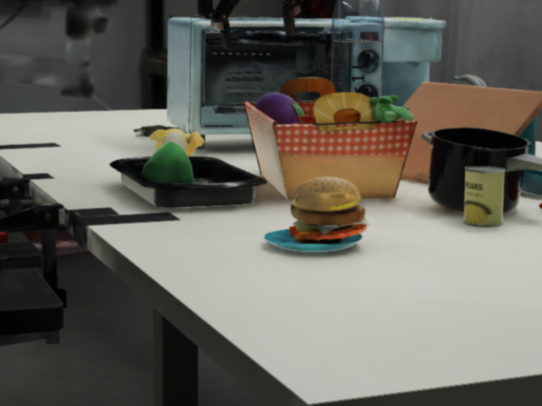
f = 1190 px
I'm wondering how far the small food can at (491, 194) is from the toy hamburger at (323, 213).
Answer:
~23 cm
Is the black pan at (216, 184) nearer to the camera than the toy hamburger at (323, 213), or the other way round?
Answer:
the toy hamburger
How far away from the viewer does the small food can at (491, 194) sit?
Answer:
~130 cm
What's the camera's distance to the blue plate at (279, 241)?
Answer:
~117 cm
